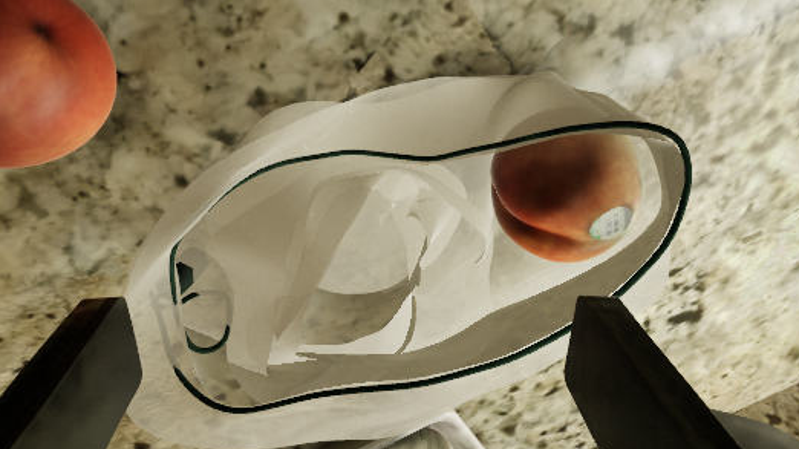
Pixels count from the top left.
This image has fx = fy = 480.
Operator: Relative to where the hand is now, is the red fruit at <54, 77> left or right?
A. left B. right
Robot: A.
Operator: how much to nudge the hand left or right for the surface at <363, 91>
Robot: 5 millimeters to the right.
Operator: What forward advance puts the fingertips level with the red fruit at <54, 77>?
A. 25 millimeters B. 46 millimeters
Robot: B.
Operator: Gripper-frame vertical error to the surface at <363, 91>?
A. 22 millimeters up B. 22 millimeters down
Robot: A.
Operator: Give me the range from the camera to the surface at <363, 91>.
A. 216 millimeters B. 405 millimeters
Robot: A.
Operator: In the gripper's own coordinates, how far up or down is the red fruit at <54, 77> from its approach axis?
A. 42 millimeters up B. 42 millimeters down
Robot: A.
